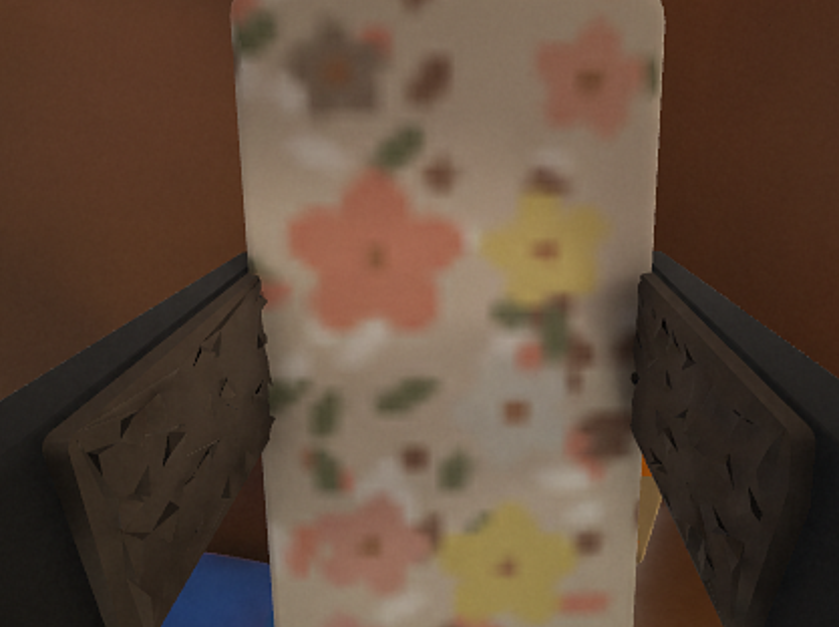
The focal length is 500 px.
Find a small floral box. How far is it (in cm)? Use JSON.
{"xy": [393, 553], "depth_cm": 7.9}
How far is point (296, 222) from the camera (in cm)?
7.1
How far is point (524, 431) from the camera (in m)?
0.076
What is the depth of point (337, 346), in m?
0.074
